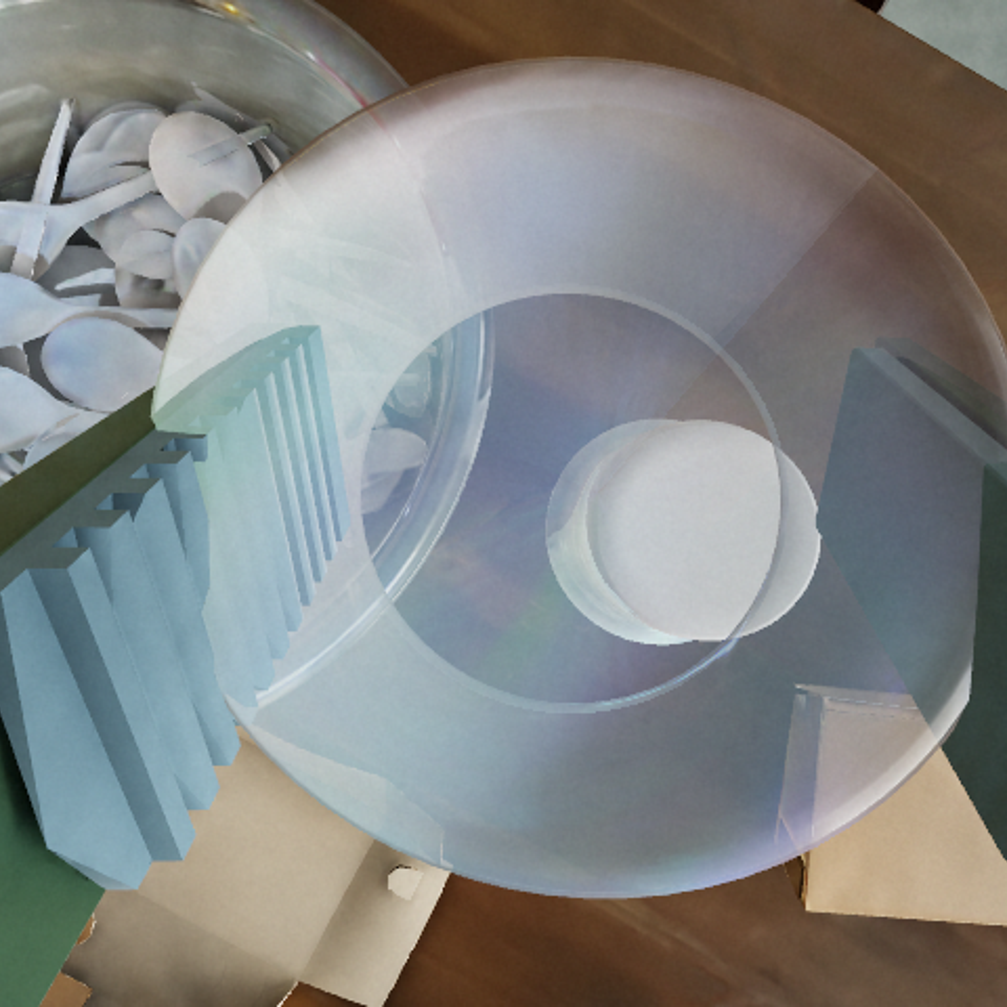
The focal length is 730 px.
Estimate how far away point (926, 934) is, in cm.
38.4
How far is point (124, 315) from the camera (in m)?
0.327
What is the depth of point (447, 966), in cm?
37.4
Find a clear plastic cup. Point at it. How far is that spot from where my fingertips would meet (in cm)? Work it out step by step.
Where the fingertips would meet: at (583, 435), depth ≈ 8.3 cm
Clear plastic cup: at (724, 458), depth ≈ 5.3 cm
Forward = object depth − fingertip depth = 5.3 − 8.3 = -3.0 cm
Right of the fingertips ≈ 1.1 cm
Down from the fingertips ≈ 0.4 cm
Distance = √(forward² + right² + down²) = √((-3.0)² + 1.1² + 0.4²) = 3.2 cm
